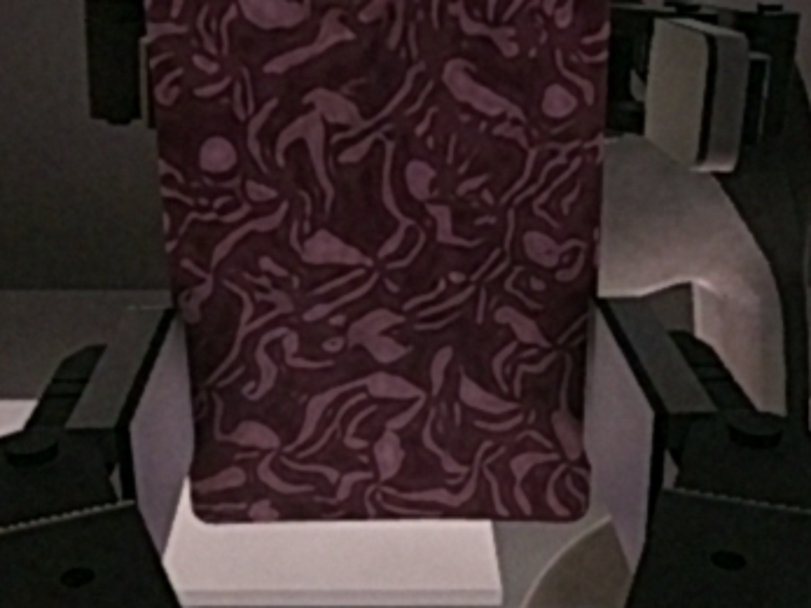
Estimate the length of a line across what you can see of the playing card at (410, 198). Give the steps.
Actual span ≈ 5.5 cm
Opposite edges: (163, 200), (602, 197)
Apparent span = √((602 - 163)² + (200 - 197)²) = 439 px
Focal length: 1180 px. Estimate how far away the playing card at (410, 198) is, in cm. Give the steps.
Depth = focal length · actual span / apparent span = 1180 · 5.5 / 439 = 14.8 cm
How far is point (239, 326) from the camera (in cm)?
15.5
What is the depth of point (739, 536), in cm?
8.7
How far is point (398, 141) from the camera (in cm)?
14.7
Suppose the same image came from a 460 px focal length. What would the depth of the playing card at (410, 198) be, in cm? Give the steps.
Depth = focal length · actual span / apparent span = 460 · 5.5 / 439 = 5.8 cm
